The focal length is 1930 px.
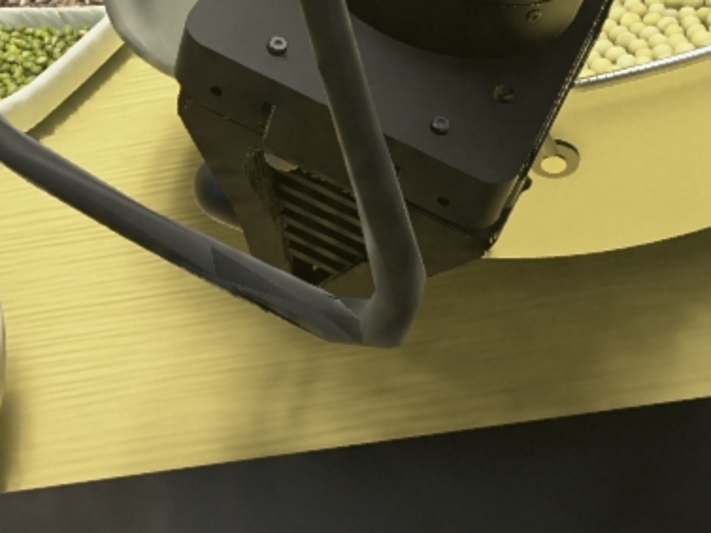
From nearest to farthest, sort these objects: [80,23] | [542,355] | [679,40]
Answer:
1. [542,355]
2. [679,40]
3. [80,23]

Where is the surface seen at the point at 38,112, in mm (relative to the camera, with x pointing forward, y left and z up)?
(663, 107, 53)

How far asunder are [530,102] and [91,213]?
3.58 inches

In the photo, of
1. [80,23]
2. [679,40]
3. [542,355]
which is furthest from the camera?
[80,23]

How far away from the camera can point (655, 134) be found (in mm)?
456

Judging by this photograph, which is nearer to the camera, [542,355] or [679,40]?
[542,355]

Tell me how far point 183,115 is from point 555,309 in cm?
16.3

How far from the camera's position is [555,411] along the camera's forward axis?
470 millimetres

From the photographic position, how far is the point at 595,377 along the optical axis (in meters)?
0.477

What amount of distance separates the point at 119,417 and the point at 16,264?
0.100m

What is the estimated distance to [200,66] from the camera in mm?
342

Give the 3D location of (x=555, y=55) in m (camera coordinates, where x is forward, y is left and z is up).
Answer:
(0.359, -0.037, 0.039)

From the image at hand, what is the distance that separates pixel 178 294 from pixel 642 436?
218 mm

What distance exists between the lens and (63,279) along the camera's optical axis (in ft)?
1.921

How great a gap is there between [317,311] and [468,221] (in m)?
0.081

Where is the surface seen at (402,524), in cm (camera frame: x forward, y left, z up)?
(37.1, -0.9, -4.9)

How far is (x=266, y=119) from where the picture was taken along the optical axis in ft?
1.191

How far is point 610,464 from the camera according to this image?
36.9 centimetres

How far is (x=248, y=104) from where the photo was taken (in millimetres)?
344

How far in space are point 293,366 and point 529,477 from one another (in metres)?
0.153

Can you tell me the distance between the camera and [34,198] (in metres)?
0.633

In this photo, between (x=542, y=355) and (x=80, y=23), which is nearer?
(x=542, y=355)
